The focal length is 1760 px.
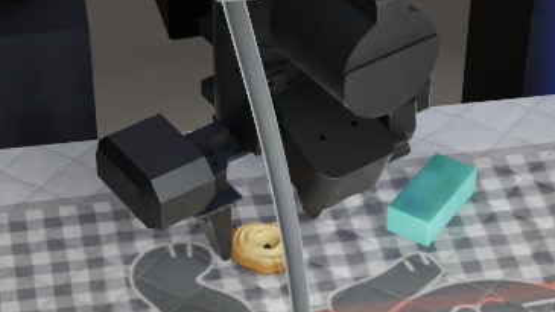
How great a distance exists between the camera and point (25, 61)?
1200 mm

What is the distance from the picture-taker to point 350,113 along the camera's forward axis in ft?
2.96

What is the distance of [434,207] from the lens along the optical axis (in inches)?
40.18

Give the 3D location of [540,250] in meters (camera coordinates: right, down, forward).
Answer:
(0.151, 0.054, 1.020)

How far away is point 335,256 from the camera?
1.01 meters

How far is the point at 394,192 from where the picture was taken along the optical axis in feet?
3.47

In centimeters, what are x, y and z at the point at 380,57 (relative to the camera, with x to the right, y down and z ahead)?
(4.8, -4.6, 82.2)

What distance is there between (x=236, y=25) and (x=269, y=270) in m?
0.54

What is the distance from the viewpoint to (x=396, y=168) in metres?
1.08

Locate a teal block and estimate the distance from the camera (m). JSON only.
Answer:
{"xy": [403, 213], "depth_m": 1.017}

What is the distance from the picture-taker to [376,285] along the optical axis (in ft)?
3.27

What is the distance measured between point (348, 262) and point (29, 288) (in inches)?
7.20

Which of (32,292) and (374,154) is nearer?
(374,154)

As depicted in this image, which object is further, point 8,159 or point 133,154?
point 8,159

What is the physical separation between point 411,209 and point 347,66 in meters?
0.22

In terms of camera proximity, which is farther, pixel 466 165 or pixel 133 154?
pixel 466 165

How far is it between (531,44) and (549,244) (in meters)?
0.44

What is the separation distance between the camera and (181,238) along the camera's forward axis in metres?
1.03
